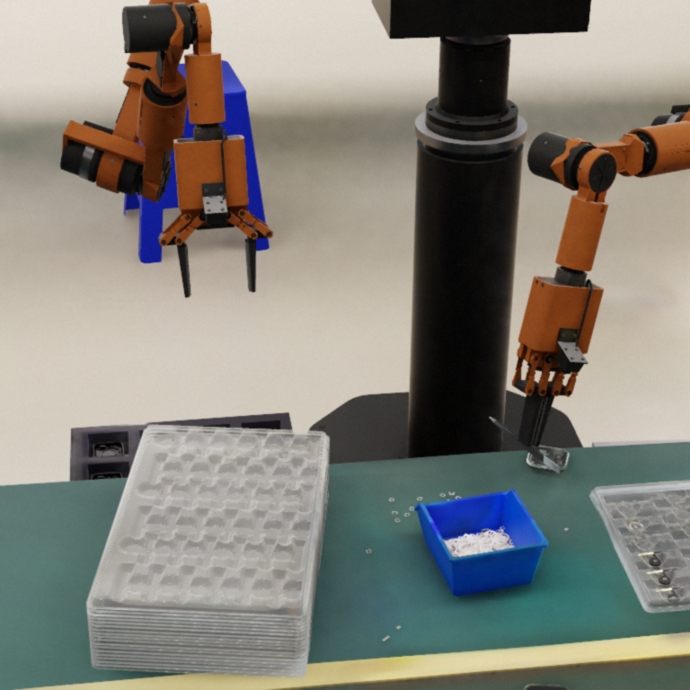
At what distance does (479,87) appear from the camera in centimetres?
206.8

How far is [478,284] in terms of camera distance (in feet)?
7.198

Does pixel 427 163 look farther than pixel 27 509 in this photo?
Yes

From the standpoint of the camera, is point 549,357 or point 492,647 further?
point 549,357

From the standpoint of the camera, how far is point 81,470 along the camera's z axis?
2.218 m

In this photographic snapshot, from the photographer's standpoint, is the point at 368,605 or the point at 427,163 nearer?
the point at 368,605

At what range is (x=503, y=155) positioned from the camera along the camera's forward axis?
211.8 cm

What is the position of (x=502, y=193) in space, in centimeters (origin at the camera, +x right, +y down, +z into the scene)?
(23.0, -22.1, 213.4)

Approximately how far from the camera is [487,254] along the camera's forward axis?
2.173 meters

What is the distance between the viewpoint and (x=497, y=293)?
2.217 m

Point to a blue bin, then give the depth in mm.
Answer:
(468, 579), 1626 mm

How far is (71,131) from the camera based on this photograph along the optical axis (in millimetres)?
1934

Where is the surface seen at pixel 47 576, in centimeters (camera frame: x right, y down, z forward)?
(-33.9, 26.3, 166.4)

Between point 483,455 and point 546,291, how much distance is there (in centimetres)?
28.3

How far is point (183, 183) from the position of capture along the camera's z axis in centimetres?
175.2

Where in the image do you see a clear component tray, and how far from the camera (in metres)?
(667, 525), 1.734 metres

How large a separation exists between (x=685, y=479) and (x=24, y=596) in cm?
82.0

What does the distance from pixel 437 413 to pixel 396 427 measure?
254 mm

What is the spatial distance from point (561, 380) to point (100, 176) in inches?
26.47
